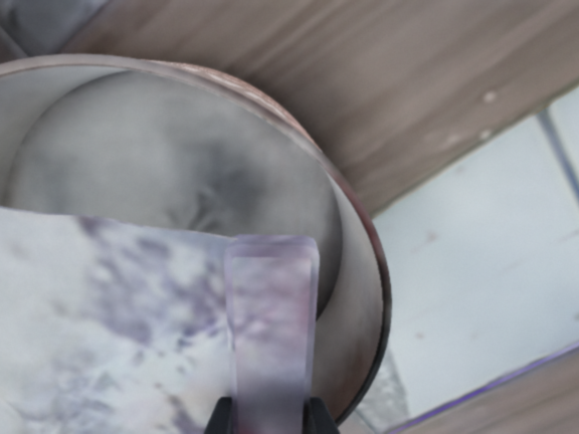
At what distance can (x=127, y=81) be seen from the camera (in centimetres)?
14.6

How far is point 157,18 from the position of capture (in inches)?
6.05

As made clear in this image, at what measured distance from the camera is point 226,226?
174 millimetres

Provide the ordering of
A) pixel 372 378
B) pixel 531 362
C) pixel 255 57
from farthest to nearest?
pixel 531 362 > pixel 255 57 > pixel 372 378

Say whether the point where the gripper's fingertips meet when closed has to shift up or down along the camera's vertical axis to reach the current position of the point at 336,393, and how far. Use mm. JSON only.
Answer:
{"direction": "down", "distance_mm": 21}

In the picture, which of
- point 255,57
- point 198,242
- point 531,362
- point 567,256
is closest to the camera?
point 198,242

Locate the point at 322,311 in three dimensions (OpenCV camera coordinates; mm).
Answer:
(17, 50, 195)

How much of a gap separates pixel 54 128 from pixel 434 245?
0.198 m

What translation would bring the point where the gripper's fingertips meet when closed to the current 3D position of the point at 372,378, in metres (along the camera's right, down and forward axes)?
(0.036, 0.007, 0.038)

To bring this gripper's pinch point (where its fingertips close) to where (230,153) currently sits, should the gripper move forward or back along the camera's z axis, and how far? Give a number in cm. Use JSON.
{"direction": "forward", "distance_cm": 6.3}

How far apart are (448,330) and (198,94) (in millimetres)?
198

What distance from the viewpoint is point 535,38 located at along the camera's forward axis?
0.169 meters

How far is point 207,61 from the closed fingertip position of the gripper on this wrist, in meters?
0.141

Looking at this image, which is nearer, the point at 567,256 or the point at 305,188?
the point at 305,188

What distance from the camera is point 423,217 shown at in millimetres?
201

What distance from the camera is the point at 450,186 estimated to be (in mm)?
196

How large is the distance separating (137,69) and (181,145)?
69 millimetres

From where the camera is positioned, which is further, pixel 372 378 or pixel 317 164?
pixel 317 164

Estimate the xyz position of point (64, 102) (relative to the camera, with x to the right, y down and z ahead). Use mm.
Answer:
(-95, -48, 147)

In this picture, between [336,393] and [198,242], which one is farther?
[336,393]

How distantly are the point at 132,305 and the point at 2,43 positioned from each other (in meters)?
0.148

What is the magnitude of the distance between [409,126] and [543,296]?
5.36 inches

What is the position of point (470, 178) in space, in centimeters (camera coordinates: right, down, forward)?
(9.2, -2.0, 19.5)

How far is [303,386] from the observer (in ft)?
0.303

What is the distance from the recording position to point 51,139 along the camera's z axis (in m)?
0.153

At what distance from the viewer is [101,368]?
92 mm
